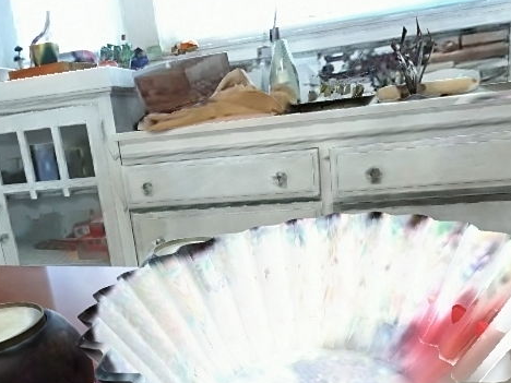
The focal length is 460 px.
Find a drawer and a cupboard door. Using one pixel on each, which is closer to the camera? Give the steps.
Drawer: at (193, 187), depth ≈ 148.2 cm
Cupboard door: at (93, 210), depth ≈ 163.9 cm
Comparison: 148.2 < 163.9
Closer to the camera: drawer
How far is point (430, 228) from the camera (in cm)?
19.7
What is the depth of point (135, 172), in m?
1.512
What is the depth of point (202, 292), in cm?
20.9
